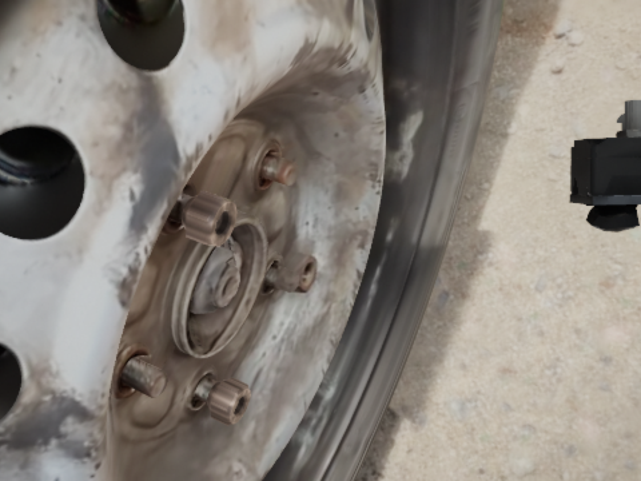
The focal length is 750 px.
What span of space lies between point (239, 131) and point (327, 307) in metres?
0.14

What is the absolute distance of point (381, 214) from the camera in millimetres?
525

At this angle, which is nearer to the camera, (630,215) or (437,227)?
(630,215)

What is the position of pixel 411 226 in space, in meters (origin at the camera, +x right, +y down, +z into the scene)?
(0.065, -0.010, 0.537)

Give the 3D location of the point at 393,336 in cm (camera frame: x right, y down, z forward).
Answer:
(5.4, 7.1, 56.1)

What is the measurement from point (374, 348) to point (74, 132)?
36.9cm

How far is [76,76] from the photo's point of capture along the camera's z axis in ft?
0.68

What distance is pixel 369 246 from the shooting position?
1.450 feet

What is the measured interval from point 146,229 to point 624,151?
0.541 ft

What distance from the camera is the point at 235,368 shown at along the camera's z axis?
40.8 centimetres

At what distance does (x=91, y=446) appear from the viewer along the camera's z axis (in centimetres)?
24.1

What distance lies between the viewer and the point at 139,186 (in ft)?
0.74

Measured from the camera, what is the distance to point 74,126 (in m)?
0.21

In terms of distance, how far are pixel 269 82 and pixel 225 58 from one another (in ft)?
0.09

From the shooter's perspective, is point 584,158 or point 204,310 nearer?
point 584,158

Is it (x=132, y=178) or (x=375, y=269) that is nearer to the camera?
(x=132, y=178)

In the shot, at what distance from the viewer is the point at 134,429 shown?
0.33m

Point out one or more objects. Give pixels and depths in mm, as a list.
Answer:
- wheel stud [142,372]: 304 mm
- lug nut [211,218]: 284 mm
